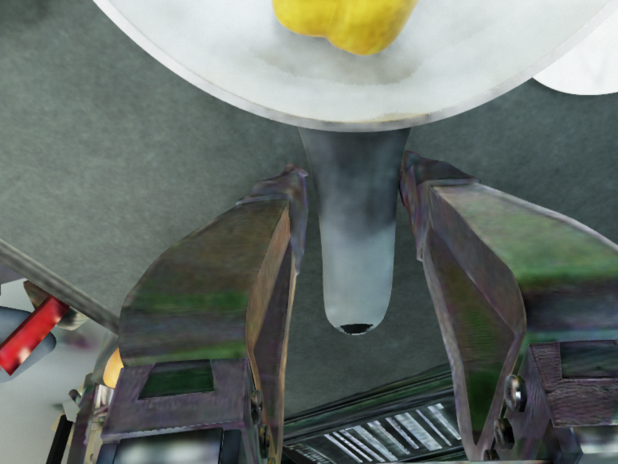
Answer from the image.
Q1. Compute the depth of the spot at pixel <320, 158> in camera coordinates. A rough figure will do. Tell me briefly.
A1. Looks like 13 centimeters.

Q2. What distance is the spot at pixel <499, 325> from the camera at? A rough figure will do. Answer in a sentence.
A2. The camera is 11 centimeters from the spot at pixel <499, 325>.

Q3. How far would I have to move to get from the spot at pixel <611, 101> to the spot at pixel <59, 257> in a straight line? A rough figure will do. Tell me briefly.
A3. 32 centimeters

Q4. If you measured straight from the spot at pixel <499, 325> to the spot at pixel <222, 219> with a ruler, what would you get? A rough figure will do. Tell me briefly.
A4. roughly 6 centimeters

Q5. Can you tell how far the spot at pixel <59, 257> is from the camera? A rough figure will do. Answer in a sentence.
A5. That's 32 centimeters.

